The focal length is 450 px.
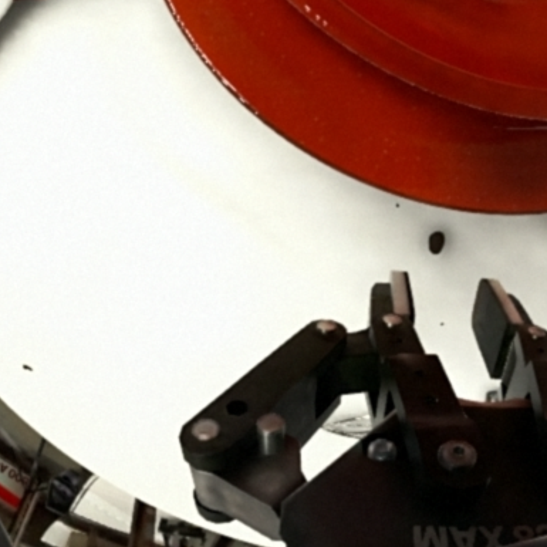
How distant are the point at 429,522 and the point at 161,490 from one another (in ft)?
1.26

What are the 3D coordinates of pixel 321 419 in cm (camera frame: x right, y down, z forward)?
(1.3, 4.0, 11.7)

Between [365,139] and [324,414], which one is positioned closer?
[324,414]

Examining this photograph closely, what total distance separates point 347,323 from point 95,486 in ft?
3.85

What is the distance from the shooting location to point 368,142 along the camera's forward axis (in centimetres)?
15.4

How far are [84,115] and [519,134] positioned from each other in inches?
7.63

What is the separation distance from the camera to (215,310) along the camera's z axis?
0.25 m

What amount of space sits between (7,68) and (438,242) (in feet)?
0.77

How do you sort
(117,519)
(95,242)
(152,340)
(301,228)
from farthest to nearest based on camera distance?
(117,519), (152,340), (95,242), (301,228)

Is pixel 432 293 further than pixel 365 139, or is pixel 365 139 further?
pixel 432 293

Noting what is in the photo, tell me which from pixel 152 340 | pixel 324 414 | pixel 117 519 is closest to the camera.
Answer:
pixel 324 414

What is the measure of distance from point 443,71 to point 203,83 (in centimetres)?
11.7

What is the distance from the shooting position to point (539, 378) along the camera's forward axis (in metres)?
0.09

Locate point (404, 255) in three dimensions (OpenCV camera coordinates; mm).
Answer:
(64, -9, 211)

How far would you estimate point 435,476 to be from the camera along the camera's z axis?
0.06 metres

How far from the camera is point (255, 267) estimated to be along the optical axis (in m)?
0.23

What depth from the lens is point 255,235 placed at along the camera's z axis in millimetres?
219

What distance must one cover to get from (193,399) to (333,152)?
206mm

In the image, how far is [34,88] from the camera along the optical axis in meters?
0.19

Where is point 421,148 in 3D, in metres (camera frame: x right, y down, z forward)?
(0.053, -0.047, 0.153)

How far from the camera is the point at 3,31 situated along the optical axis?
17.7 cm

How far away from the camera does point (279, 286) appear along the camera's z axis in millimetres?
233
